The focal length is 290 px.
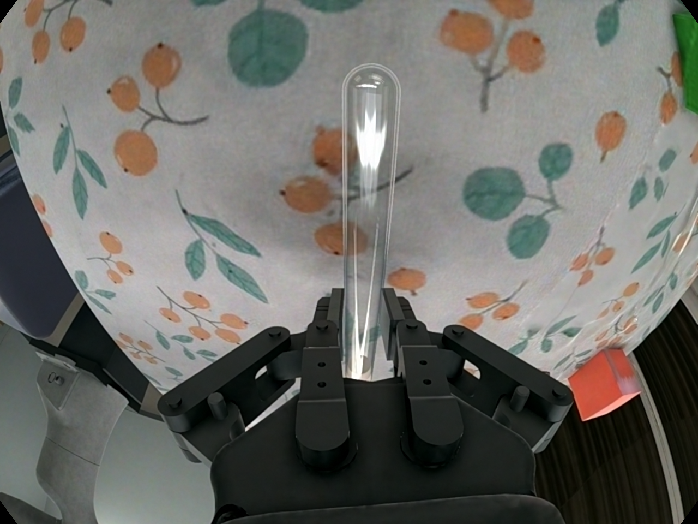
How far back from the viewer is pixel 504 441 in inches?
2.26

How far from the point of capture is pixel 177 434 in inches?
2.57

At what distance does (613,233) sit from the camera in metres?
0.146

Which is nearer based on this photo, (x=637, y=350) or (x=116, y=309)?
(x=116, y=309)

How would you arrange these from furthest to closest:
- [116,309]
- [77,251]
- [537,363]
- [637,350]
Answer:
[637,350]
[537,363]
[116,309]
[77,251]

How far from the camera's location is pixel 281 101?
105 millimetres

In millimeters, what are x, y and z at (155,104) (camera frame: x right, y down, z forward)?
(-89, -73, 100)

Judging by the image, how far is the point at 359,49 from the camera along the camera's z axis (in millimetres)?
91

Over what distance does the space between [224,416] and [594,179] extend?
0.207 m

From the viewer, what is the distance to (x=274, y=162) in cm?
12.2

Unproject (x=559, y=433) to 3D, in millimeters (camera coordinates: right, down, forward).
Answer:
(630, 514, 604)

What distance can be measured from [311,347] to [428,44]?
12.1cm

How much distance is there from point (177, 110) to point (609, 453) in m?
1.089

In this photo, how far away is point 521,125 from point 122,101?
0.193 meters

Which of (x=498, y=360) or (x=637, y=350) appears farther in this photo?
(x=637, y=350)

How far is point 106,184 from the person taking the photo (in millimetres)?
127

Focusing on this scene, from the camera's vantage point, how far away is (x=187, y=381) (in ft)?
0.255

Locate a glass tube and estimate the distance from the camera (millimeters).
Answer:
[364,226], 110 millimeters

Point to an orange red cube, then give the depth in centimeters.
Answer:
[591, 387], 25.3 centimeters
